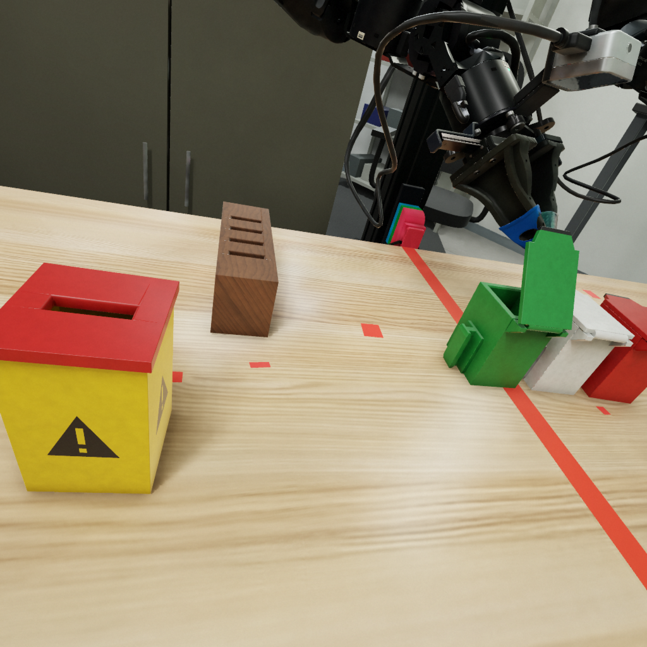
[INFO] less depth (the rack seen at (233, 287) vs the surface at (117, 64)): rack seen at (233, 287)
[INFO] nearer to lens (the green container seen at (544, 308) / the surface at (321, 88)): green container seen at (544, 308)
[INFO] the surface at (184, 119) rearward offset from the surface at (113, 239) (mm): 555
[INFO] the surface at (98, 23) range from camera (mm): 823
